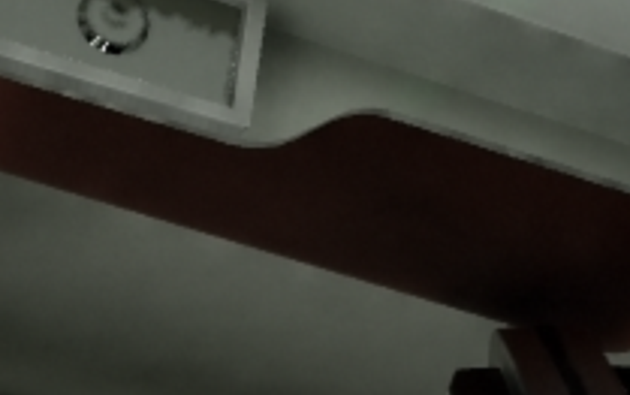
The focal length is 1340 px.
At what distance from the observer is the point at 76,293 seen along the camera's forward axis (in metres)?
0.286

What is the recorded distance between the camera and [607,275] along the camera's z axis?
0.512 feet

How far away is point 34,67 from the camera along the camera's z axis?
0.094 metres

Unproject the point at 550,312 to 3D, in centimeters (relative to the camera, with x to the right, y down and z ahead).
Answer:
(2.9, 1.4, 16.8)

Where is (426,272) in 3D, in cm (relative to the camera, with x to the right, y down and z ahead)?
(1.3, 0.9, 16.1)

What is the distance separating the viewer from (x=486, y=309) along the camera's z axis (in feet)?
0.555

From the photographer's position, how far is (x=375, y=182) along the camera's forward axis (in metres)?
0.140

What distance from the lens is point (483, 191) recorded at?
0.139 m

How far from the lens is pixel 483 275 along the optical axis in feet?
0.524

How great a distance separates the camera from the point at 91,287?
281mm

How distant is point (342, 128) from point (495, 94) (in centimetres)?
2.0

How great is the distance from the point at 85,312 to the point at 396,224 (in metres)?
0.160

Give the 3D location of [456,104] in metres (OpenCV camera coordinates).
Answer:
(0.012, -0.008, 0.114)

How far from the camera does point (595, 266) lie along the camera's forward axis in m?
0.154
